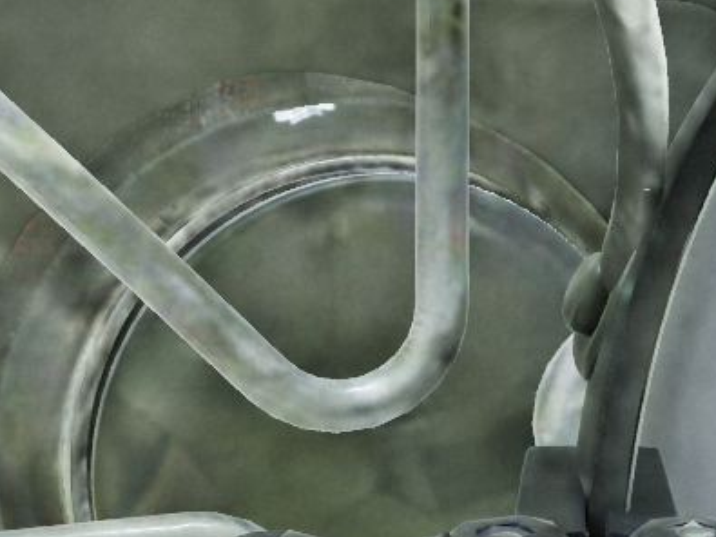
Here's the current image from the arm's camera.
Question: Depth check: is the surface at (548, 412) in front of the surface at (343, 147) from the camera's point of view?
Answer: yep

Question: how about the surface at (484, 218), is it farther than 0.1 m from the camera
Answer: yep

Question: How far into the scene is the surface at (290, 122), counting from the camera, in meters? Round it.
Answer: 0.26 m

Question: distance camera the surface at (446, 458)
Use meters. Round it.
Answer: 0.25 m

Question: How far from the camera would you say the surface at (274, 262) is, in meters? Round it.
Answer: 0.24 m

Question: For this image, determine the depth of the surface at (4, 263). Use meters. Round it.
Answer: 0.25 m

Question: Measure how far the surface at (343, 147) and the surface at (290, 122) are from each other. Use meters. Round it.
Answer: 0.01 m

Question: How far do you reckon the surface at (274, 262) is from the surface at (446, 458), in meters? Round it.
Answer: 0.04 m

